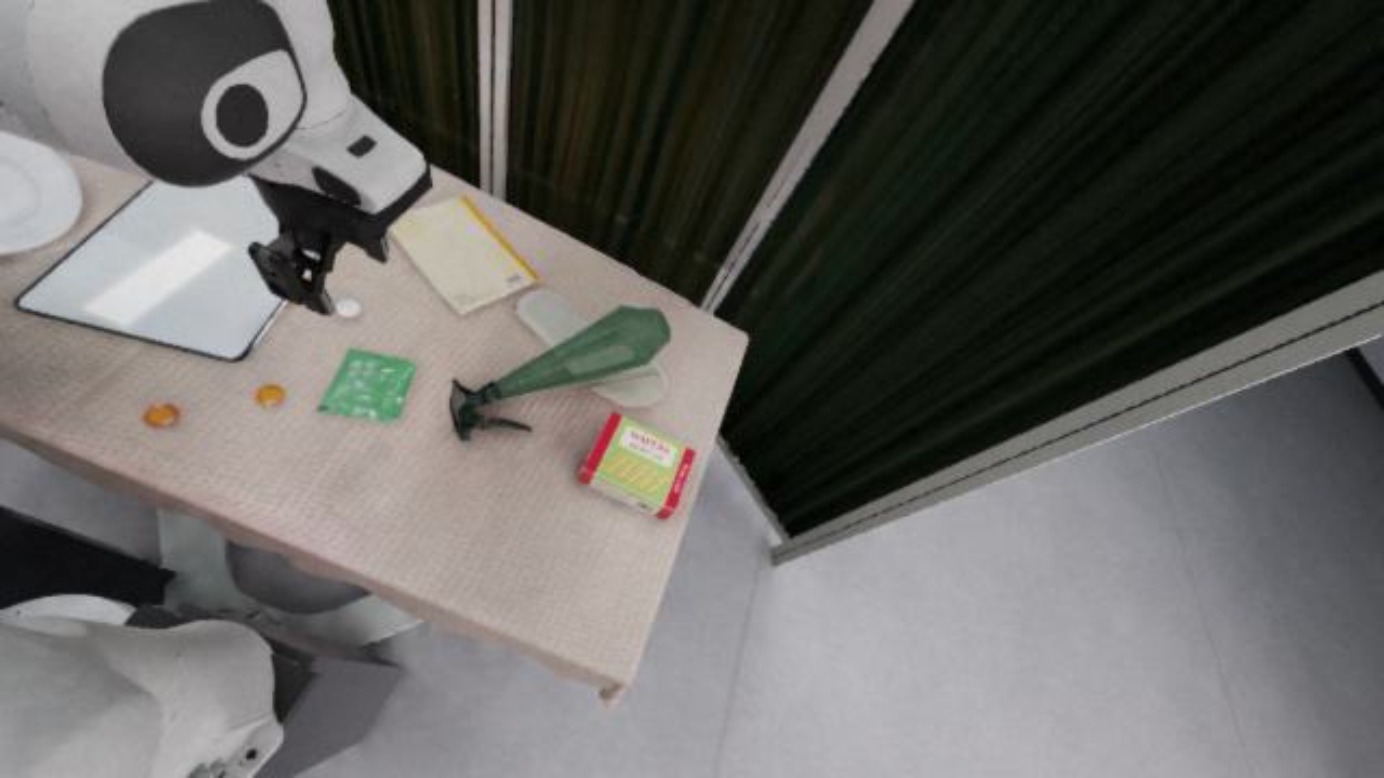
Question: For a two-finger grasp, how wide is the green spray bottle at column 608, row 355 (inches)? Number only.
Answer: 3.1

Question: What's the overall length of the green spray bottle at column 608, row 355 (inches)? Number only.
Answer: 9.0

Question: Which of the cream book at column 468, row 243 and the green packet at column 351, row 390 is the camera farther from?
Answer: cream book

